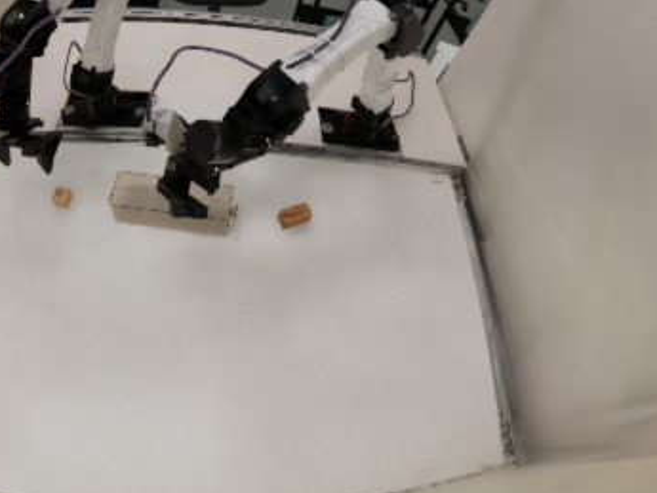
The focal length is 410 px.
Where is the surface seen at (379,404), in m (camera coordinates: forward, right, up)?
(0.693, 0.094, -0.285)

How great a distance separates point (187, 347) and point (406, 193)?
58.3 centimetres

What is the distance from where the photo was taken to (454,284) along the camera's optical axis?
0.853 m

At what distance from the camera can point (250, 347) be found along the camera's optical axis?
0.672 m

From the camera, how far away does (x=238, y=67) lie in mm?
949

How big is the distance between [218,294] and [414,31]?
546 millimetres

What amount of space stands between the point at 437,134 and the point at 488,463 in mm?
819

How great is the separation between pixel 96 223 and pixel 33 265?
0.147 metres

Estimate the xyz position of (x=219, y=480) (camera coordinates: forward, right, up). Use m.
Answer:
(0.559, -0.171, -0.376)

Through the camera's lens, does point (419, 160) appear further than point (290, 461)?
Yes

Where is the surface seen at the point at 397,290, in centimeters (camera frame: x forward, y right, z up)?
(80.5, 13.8, -8.8)

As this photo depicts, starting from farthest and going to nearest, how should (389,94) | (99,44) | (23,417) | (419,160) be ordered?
(419,160) > (389,94) > (99,44) > (23,417)

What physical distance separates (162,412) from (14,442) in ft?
0.906

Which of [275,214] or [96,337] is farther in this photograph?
[275,214]

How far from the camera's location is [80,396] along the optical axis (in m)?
0.545

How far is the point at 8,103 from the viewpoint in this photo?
0.451m

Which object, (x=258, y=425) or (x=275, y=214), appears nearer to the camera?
(x=258, y=425)

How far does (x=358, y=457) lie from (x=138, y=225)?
581 millimetres

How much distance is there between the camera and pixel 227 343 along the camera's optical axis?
2.174 ft

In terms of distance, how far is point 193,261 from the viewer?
70.6 cm

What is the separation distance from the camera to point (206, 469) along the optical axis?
22.10 inches

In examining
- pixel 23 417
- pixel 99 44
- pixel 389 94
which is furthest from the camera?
pixel 389 94

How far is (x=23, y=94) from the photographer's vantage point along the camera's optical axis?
0.467m
